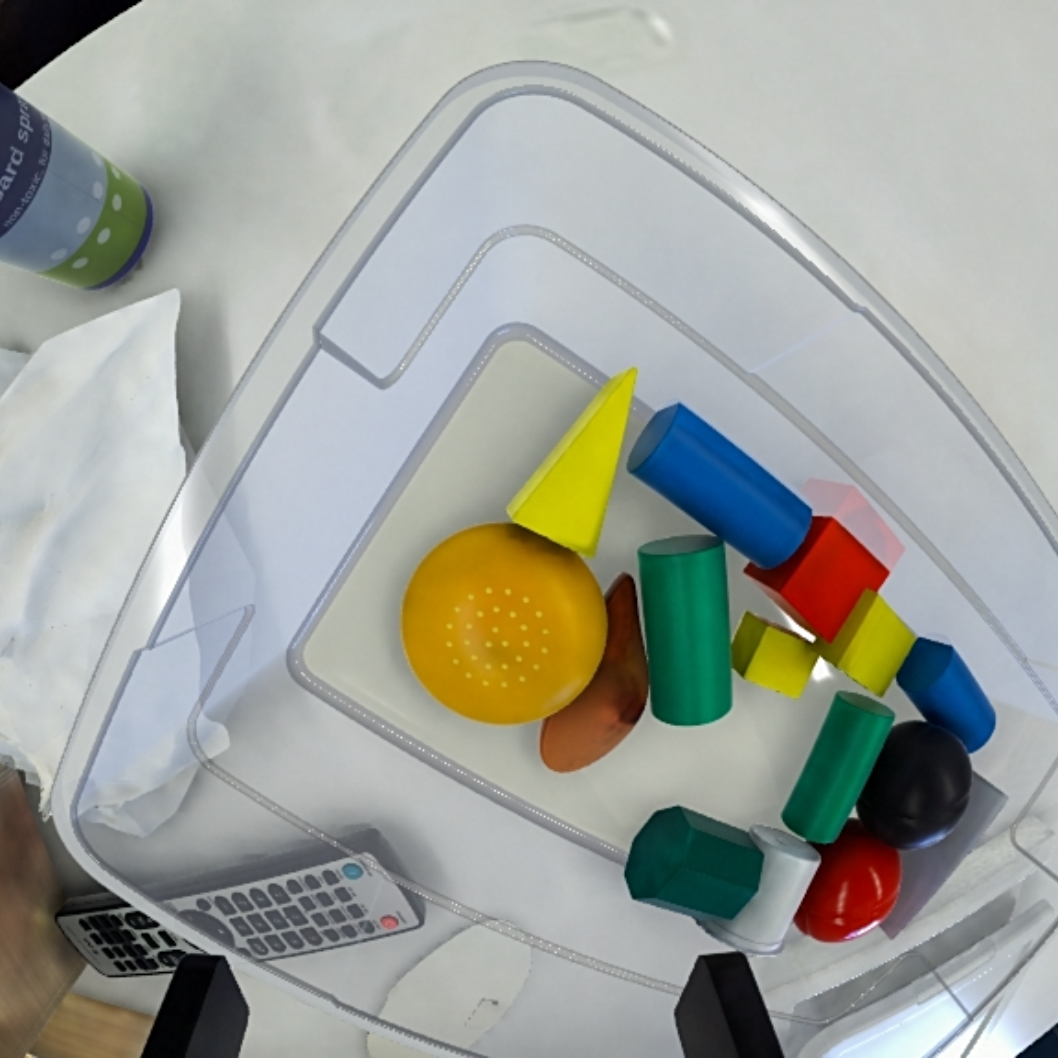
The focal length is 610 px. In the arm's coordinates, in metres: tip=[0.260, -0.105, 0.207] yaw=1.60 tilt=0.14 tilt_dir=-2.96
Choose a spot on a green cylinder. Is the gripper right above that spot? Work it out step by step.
Green cylinder: at (849, 754)
Spot straight below the gripper: (466, 706)
Gap right in the picture ≈ 0.151 m
Gap up in the picture ≈ -0.028 m
Picture right, in the arm's axes = (cos(yaw), sin(yaw)) = (cos(1.60), sin(1.60)) = (-0.029, 1.000)
Picture up, in the arm's axes = (-sin(yaw), cos(yaw)) = (-1.000, -0.029)
Move = gap right · picture right + gap up · picture up = 0.151 · (-0.029, 1.000) + (-0.028) · (-1.000, -0.029) = (0.024, 0.152) m
Goal = tip + move = (0.260, -0.105) + (0.024, 0.152) = (0.284, 0.047) m
Length of the move = √(0.024² + 0.152²) = 0.154 m
Lined up (within 0.02 m)? 0.154 ≥ 0.02, so no
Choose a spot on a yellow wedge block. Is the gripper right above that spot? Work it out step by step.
Yellow wedge block: at (588, 463)
Spot straight below the gripper: (466, 706)
Gap right in the picture ≈ 0.037 m
Gap up in the picture ≈ 0.081 m
Picture right, in the arm's axes = (cos(yaw), sin(yaw)) = (cos(1.60), sin(1.60)) = (-0.029, 1.000)
Picture up, in the arm's axes = (-sin(yaw), cos(yaw)) = (-1.000, -0.029)
Move = gap right · picture right + gap up · picture up = 0.037 · (-0.029, 1.000) + 0.081 · (-1.000, -0.029) = (-0.082, 0.035) m
Goal = tip + move = (0.260, -0.105) + (-0.082, 0.035) = (0.178, -0.070) m
Length of the move = √((-0.082)² + 0.035²) = 0.089 m
Lined up (within 0.02 m)? 0.089 ≥ 0.02, so no
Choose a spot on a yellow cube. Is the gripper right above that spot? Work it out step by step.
Yellow cube: at (776, 658)
Spot straight below the gripper: (466, 706)
Gap right in the picture ≈ 0.111 m
Gap up in the picture ≈ 0.014 m
Picture right, in the arm's axes = (cos(yaw), sin(yaw)) = (cos(1.60), sin(1.60)) = (-0.029, 1.000)
Picture up, in the arm's axes = (-sin(yaw), cos(yaw)) = (-1.000, -0.029)
Move = gap right · picture right + gap up · picture up = 0.111 · (-0.029, 1.000) + 0.014 · (-1.000, -0.029) = (-0.017, 0.111) m
Goal = tip + move = (0.260, -0.105) + (-0.017, 0.111) = (0.243, 0.006) m
Length of the move = √((-0.017)² + 0.111²) = 0.112 m
Lined up (within 0.02 m)? 0.112 ≥ 0.02, so no
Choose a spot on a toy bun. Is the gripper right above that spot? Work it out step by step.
Toy bun: at (518, 590)
Spot straight below the gripper: (466, 706)
Gap right in the picture ≈ 0.017 m
Gap up in the picture ≈ 0.042 m
Picture right, in the arm's axes = (cos(yaw), sin(yaw)) = (cos(1.60), sin(1.60)) = (-0.029, 1.000)
Picture up, in the arm's axes = (-sin(yaw), cos(yaw)) = (-1.000, -0.029)
Move = gap right · picture right + gap up · picture up = 0.017 · (-0.029, 1.000) + 0.042 · (-1.000, -0.029) = (-0.042, 0.016) m
Goal = tip + move = (0.260, -0.105) + (-0.042, 0.016) = (0.218, -0.089) m
Length of the move = √((-0.042)² + 0.016²) = 0.045 m
Lined up (within 0.02 m)? 0.045 ≥ 0.02, so no
